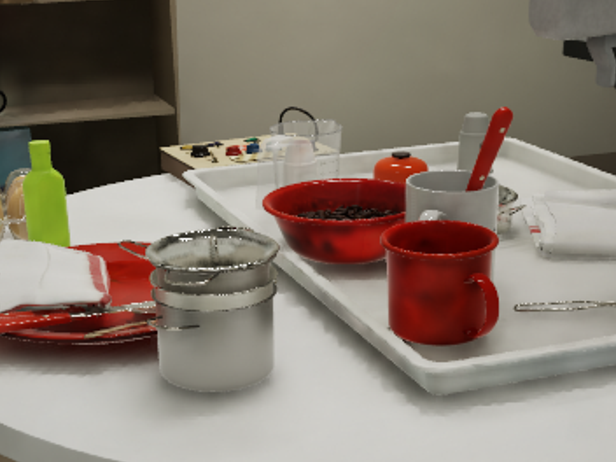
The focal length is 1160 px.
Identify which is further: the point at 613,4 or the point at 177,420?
the point at 613,4

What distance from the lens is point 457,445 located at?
30.42 inches

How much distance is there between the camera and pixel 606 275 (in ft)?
3.54

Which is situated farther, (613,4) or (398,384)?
(613,4)

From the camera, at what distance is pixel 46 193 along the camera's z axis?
3.757ft

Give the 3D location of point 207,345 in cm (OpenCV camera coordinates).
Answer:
(-7.3, 8.3, 83.9)

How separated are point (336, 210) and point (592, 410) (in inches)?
17.06

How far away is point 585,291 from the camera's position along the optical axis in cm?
103.8

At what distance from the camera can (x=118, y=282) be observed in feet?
3.57

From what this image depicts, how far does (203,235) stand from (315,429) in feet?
0.63

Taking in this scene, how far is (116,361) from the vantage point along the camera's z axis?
2.994 feet

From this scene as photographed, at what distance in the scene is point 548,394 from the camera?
0.85 metres

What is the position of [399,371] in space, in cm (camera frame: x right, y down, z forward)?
(7.0, 10.8, 88.9)

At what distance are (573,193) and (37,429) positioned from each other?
66.5 cm

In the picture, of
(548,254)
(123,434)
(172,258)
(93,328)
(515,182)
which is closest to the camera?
(123,434)

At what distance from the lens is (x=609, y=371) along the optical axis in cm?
88.6

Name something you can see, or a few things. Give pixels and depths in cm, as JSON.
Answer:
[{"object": "steel canister", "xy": [230, 347], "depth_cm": 84.2}, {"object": "red mug", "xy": [455, 293], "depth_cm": 90.0}]

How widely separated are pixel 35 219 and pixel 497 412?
1.765ft
